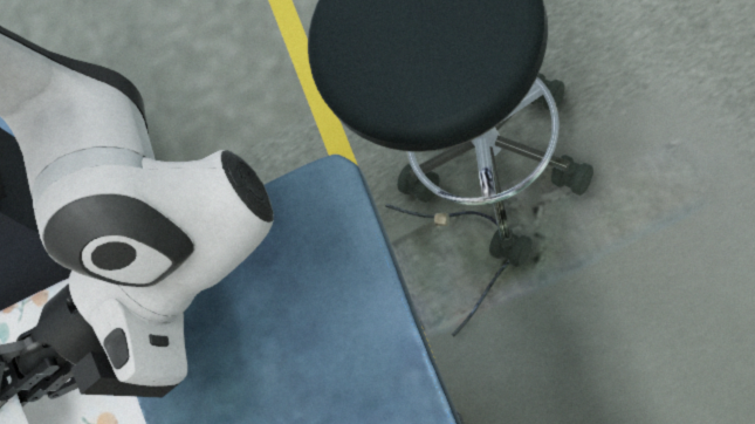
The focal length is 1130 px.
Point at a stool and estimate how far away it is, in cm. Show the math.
Location: (444, 22)
Edges: (392, 148), (547, 17)
Size in pixels = sqrt((547 - 392)^2 + (148 - 17)^2) = 203 px
Actual size: about 25.9 cm
Depth = focal length * actual size / size in pixels = 1130 * 25.9 / 203 = 144.2 cm
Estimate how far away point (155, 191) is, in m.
0.857
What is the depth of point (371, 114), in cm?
143.2
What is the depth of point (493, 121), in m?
1.431
